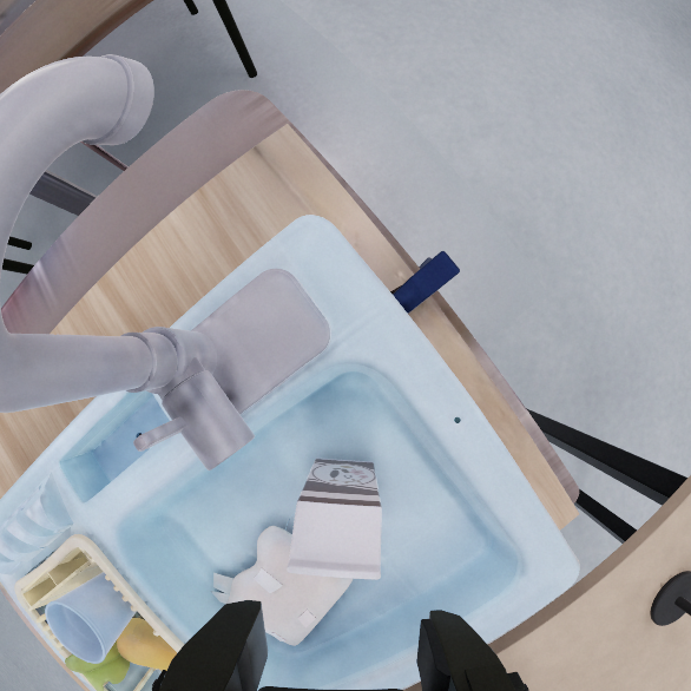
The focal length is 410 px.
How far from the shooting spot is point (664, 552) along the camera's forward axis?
29.4cm

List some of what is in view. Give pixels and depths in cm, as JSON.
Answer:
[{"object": "blue cup", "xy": [97, 624], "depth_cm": 17.4}, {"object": "gray toy faucet knob", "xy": [211, 434], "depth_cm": 15.0}]

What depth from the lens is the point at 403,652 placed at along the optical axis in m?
0.203

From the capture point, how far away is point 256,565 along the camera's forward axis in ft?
0.814

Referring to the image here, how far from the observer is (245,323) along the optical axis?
190 millimetres

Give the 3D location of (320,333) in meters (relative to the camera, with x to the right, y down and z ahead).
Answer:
(-0.012, -0.006, 0.187)

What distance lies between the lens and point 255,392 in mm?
189

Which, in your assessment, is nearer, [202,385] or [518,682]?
[518,682]

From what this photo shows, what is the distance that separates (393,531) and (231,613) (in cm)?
16.8

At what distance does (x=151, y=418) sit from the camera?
246mm

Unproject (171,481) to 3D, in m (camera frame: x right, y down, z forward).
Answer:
(-0.099, 0.077, 0.210)

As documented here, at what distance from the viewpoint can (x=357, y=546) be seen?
161 mm

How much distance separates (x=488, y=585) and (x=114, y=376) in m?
0.237

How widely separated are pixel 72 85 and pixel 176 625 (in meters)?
0.286

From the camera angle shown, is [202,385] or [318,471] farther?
[318,471]

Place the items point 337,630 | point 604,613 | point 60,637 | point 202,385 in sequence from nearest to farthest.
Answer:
point 202,385 < point 60,637 < point 337,630 < point 604,613

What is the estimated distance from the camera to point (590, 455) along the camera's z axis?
22.42 inches

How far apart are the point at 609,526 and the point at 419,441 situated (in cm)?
78.9
